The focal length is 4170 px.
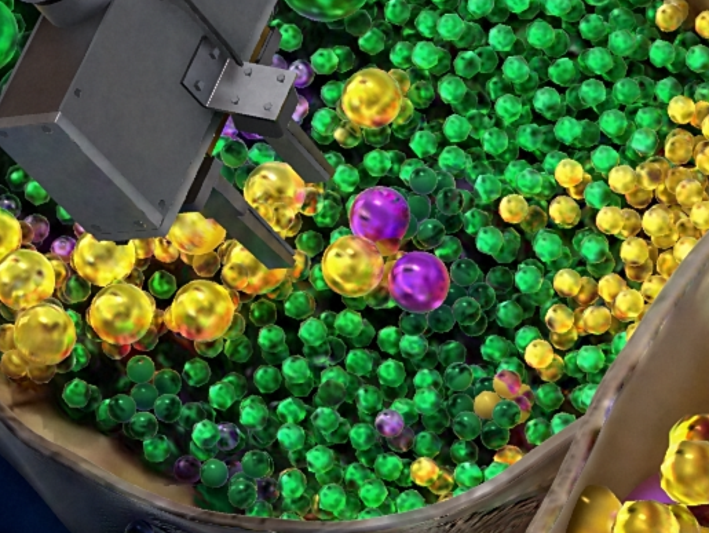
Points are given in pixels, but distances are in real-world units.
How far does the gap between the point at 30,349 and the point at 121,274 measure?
0.212ft

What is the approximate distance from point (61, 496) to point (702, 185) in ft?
1.129

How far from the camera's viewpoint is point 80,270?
2.016 meters

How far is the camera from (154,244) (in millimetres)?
2030

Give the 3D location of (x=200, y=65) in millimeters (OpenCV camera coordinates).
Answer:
(-68, -89, 1851)

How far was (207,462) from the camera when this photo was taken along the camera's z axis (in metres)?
1.975

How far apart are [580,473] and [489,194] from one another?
252 mm

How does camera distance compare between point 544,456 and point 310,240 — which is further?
point 310,240

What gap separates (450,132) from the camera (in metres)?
2.043

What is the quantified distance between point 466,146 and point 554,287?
0.114m

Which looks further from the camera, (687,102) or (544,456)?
(687,102)

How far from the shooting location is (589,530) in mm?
1839

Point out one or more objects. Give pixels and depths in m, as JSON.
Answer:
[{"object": "gold bead", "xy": [13, 273], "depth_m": 2.004}, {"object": "purple bead", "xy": [415, 287], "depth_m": 1.978}]

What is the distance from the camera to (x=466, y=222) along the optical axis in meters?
2.023

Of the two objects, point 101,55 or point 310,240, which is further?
point 310,240

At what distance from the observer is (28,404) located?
2000mm

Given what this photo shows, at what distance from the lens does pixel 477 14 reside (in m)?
2.070

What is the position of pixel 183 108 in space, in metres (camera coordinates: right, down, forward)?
(-0.075, -0.070, 1.844)
